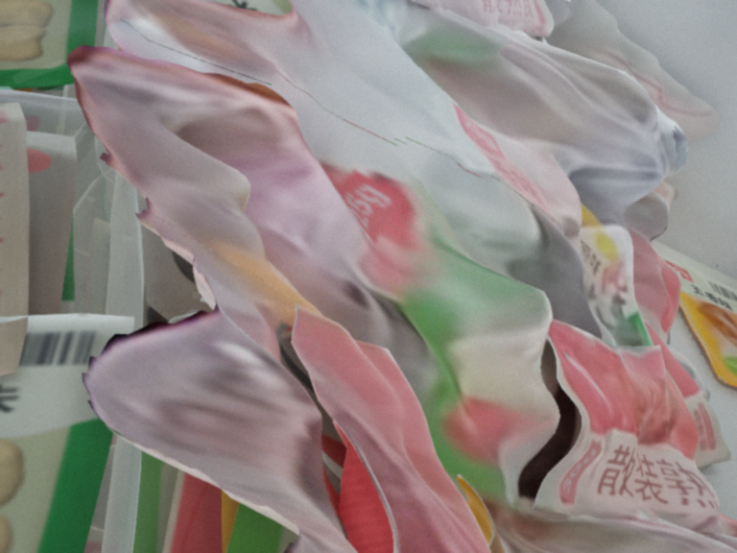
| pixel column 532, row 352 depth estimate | 455 millimetres |
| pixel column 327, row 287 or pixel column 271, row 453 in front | Pixel column 271, row 453 |
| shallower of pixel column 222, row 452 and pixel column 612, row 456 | Pixel column 222, row 452 |
